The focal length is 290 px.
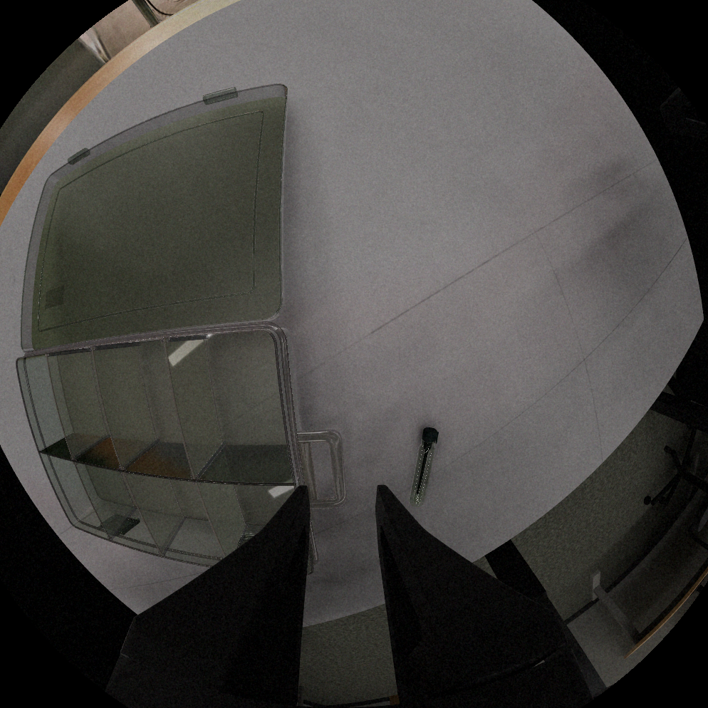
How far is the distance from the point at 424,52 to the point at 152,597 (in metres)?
0.543

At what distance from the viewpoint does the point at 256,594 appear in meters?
0.037

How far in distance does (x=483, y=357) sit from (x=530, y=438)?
0.228 feet

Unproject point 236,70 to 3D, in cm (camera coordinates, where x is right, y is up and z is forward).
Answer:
(-7.6, 18.4, 11.1)

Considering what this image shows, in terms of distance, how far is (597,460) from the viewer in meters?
0.169

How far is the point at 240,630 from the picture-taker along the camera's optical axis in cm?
2.7

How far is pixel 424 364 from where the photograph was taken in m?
0.148

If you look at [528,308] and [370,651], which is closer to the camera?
[528,308]

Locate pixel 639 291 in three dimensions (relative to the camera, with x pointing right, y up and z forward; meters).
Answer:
(0.228, 0.050, 0.147)

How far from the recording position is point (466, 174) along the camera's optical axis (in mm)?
132

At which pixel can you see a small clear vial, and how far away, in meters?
(425, 452), 0.146 meters

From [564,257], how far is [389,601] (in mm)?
198

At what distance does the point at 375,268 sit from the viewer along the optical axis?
0.139m

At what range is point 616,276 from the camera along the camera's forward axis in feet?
0.475

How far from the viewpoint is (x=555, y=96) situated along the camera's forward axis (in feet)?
0.393

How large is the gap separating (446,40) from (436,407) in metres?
0.258

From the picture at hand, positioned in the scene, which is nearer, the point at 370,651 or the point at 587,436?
the point at 587,436

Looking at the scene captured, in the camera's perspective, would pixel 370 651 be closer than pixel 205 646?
No
